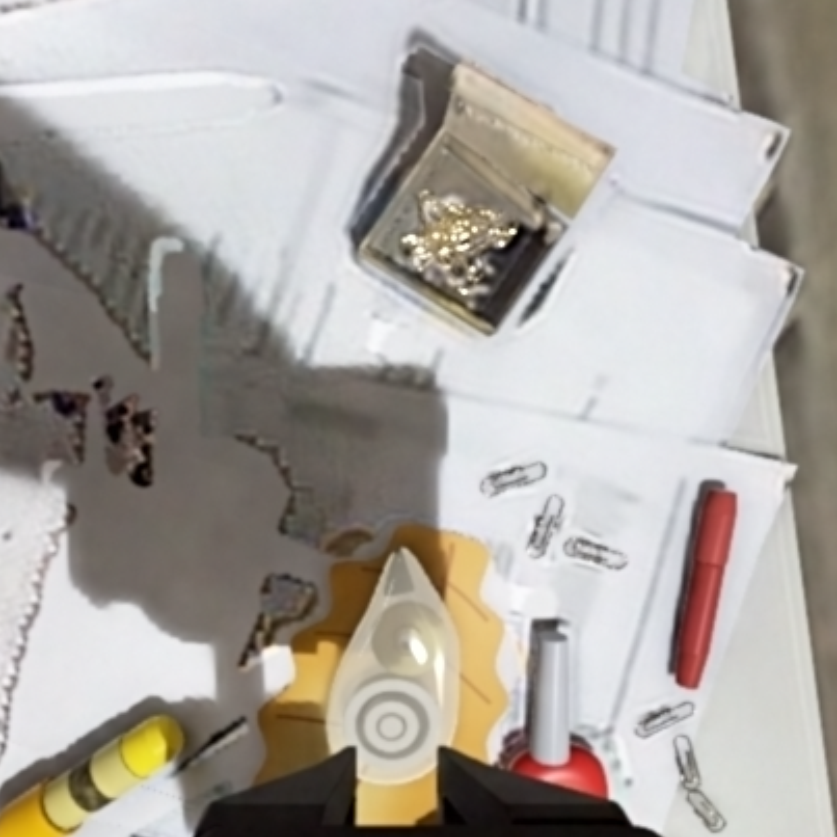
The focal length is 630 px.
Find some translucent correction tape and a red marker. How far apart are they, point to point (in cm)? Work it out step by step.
Translucent correction tape: pixel (416, 709), depth ~ 20.8 cm
Red marker: pixel (698, 626), depth ~ 20.9 cm
Gap in the image plane ~ 9.8 cm
Depth gap = 20.9 - 20.8 = 0.1 cm
Total distance = sqrt(gap in the image plane**2 + depth gap**2) = sqrt(9.8**2 + 0.1**2) = 9.8 cm
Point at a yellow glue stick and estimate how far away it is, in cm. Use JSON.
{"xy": [140, 754], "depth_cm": 20.6}
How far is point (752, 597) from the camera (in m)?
0.220
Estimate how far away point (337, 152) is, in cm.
19.3
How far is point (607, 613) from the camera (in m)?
0.218
